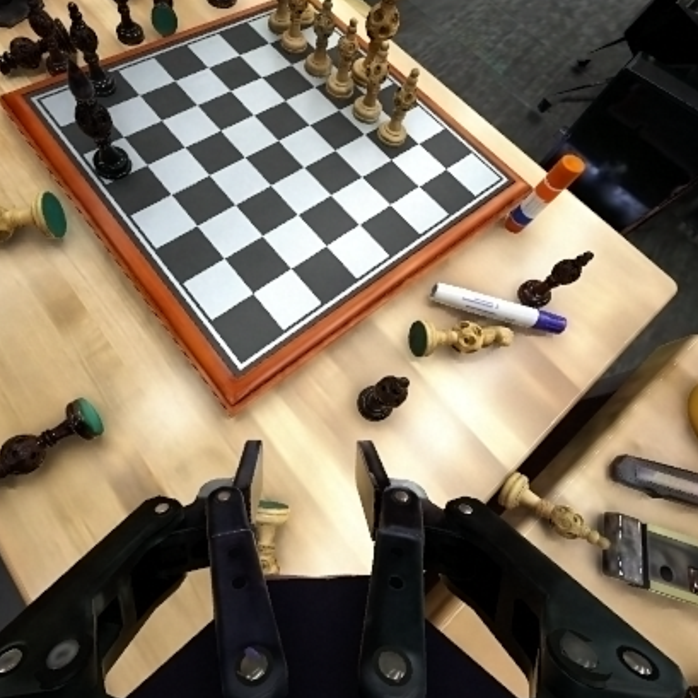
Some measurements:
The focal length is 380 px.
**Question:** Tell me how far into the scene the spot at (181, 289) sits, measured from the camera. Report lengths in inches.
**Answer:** Around 11 inches

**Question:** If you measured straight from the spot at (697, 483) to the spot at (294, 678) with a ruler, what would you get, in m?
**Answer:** Around 0.38 metres

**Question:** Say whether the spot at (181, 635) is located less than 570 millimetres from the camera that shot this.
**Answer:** Yep

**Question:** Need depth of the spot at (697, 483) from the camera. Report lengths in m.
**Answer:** Around 0.34 metres

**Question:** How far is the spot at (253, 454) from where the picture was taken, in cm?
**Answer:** Around 15 centimetres

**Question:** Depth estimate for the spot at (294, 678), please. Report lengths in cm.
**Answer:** Around 7 centimetres

